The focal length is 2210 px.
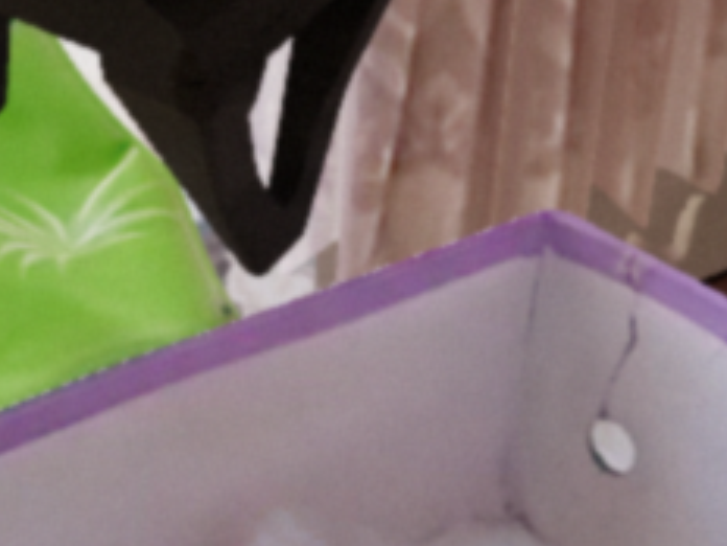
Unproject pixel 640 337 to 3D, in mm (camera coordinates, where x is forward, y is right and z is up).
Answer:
(656, 83, -19)

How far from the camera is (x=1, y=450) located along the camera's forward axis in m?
0.567

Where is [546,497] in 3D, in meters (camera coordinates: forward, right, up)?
(0.708, 0.059, -0.072)

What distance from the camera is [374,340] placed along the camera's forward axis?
63.9cm

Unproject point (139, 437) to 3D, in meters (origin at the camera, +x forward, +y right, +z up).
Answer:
(0.598, -0.060, -0.044)

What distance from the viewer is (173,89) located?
1.109 ft

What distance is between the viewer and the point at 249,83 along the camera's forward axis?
34.7cm

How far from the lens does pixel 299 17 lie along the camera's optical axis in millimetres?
350

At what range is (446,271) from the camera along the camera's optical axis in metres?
0.644

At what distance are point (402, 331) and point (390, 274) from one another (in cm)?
2.2

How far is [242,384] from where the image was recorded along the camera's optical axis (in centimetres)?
61.4

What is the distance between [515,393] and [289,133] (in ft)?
1.003

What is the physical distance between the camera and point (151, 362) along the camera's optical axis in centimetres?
58.8

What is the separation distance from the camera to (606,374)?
26.43 inches
